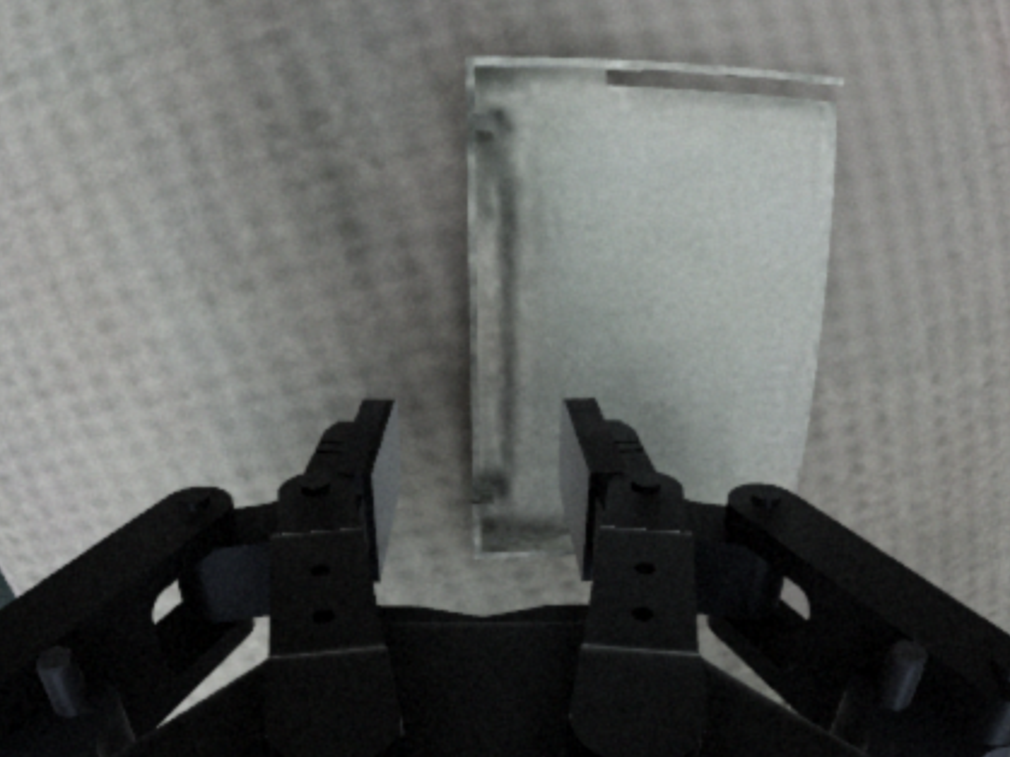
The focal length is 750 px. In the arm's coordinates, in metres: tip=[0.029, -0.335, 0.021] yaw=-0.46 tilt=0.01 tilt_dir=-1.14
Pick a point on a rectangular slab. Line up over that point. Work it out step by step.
Rectangular slab: at (613, 259)
Where the gripper would land: (478, 380)
Gap right in the picture ~ 0.036 m
Gap up in the picture ~ 0.030 m
Picture right, in the arm's axes = (cos(yaw), sin(yaw)) = (cos(-0.46), sin(-0.46)) = (0.896, -0.444)
Picture up, in the arm's axes = (-sin(yaw), cos(yaw)) = (0.444, 0.896)
Move = gap right * picture right + gap up * picture up = 0.036 * (0.896, -0.444) + 0.030 * (0.444, 0.896) = (0.046, 0.011) m
Target = tip + move = (0.029, -0.335) + (0.046, 0.011) = (0.075, -0.324) m
Distance to move = sqrt(0.046**2 + 0.011**2) = 0.047 m
Lined up before moving (within 0.02 m)? 0.047 >= 0.02, so no
